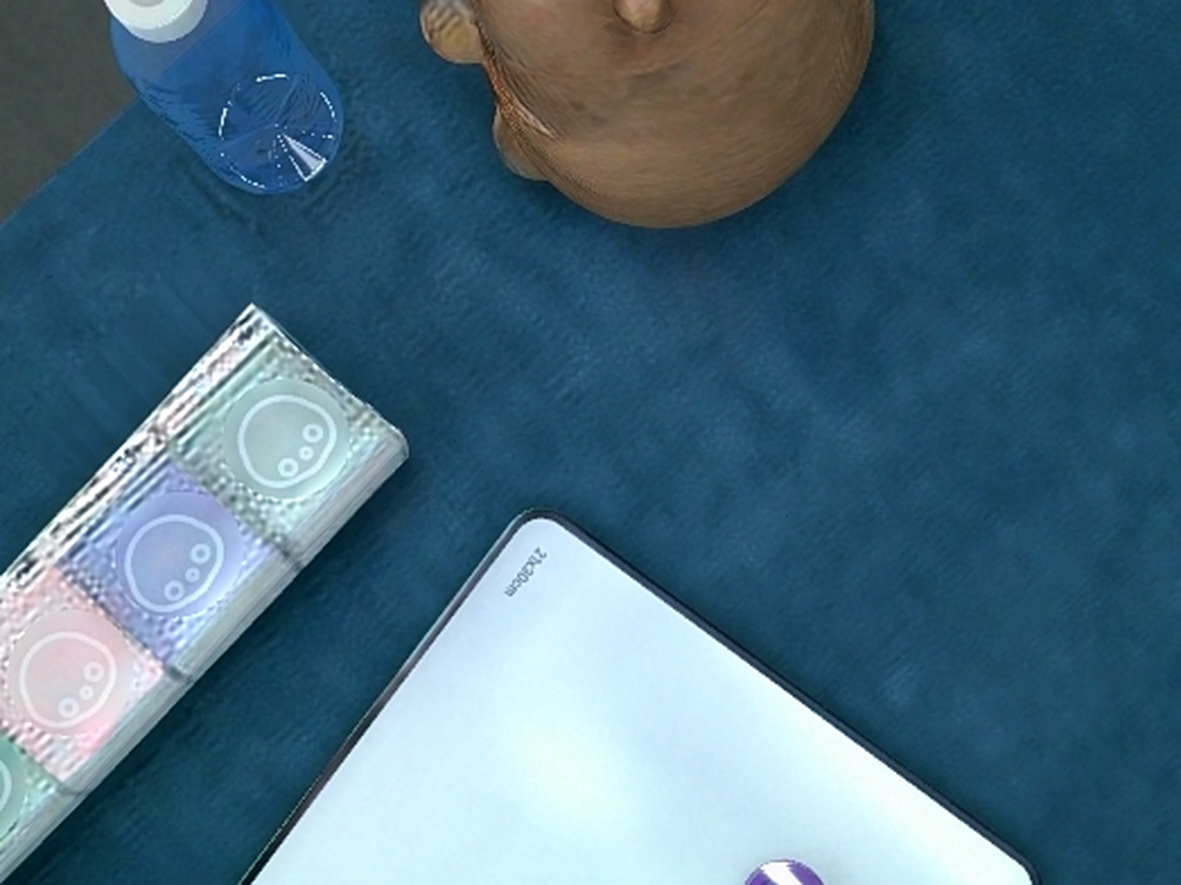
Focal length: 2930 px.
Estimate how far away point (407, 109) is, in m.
1.081
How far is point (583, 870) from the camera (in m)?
1.020
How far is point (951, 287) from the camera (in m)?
1.052
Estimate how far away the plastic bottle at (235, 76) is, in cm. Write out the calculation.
Actual size ≈ 5.2 cm
Edges: (173, 130), (292, 29)
Apparent size = √((292 - 173)² + (130 - 29)²) = 156 px
Depth = focal length × actual size / apparent size = 2930 × 5.2 / 156 = 97.7 cm
